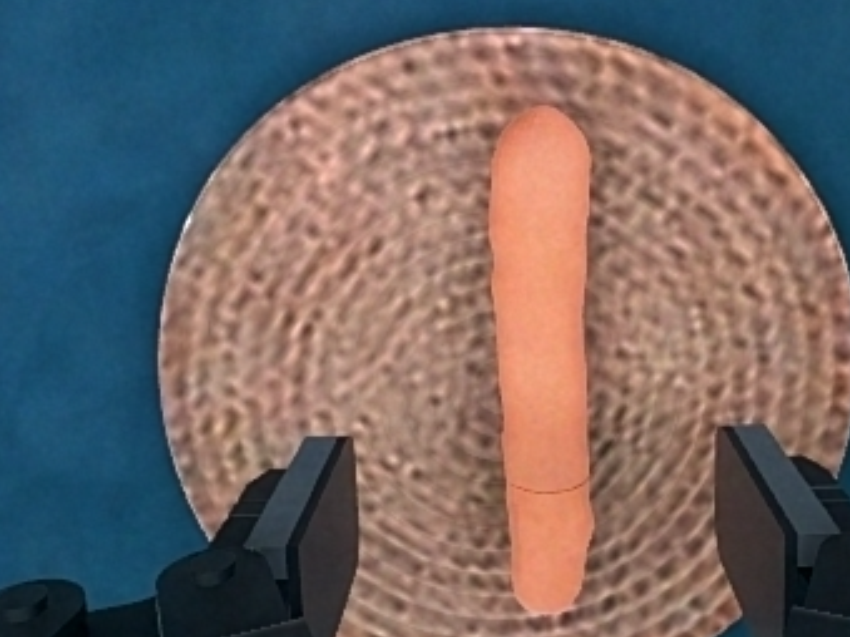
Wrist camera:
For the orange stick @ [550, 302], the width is 1.9 cm.
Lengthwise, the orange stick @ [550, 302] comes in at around 8.2 cm.
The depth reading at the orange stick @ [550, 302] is 20.2 cm.
